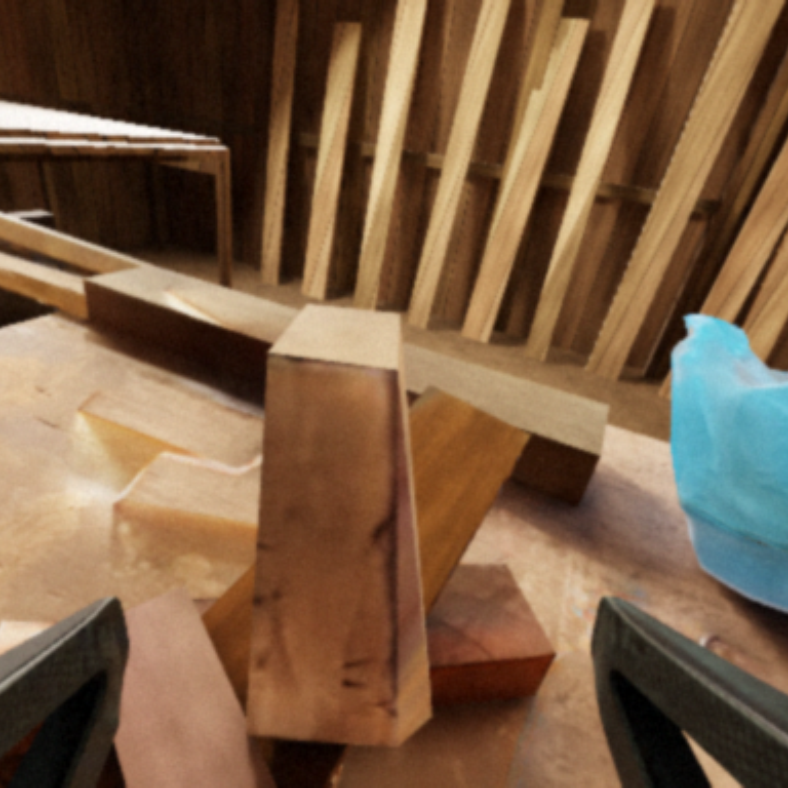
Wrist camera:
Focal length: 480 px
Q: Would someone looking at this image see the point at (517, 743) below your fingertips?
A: yes
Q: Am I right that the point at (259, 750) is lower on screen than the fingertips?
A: yes
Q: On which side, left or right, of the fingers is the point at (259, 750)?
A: left
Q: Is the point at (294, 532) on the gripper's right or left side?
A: left
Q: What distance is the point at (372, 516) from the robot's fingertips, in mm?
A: 42
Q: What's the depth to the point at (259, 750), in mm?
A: 181
